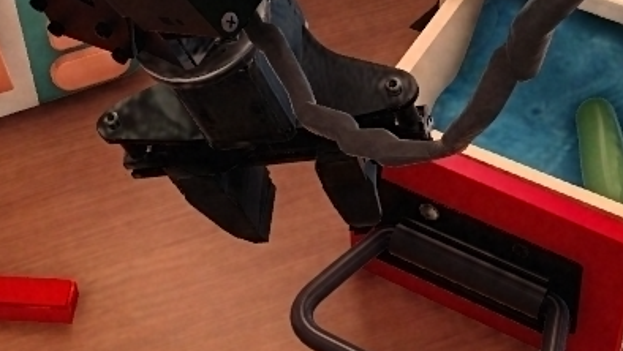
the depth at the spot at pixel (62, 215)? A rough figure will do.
roughly 59 cm

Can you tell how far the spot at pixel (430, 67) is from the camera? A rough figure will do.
roughly 55 cm

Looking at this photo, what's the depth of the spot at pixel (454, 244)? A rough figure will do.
roughly 51 cm

